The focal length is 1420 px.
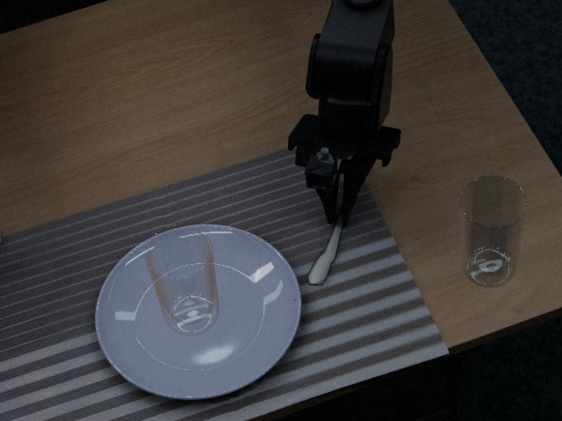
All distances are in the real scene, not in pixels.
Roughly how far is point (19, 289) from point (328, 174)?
0.354 m

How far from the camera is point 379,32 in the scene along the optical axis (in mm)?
1353

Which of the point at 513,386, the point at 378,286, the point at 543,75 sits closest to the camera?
the point at 378,286

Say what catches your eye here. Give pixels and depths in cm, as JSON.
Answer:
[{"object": "silver table knife", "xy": [323, 267], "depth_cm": 142.8}, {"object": "clear drinking glass", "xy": [186, 257], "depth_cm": 137.3}]

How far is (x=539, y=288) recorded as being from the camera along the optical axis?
1.402 m

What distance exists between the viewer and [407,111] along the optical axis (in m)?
1.552

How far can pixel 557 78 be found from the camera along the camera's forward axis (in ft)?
8.256

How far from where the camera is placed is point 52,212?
4.940ft

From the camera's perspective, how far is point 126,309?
1413 mm

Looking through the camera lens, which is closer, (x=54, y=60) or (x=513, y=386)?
(x=54, y=60)

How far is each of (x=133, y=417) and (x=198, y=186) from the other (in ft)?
0.918

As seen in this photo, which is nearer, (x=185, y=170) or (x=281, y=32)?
(x=185, y=170)

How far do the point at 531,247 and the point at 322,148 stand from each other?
258 millimetres

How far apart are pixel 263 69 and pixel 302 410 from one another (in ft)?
1.367

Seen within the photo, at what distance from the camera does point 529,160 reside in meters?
1.498

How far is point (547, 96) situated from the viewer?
2.494 m

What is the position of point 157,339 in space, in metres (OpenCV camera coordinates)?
(-0.121, 0.127, 1.392)

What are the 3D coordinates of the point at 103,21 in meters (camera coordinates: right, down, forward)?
(-0.210, -0.223, 1.672)
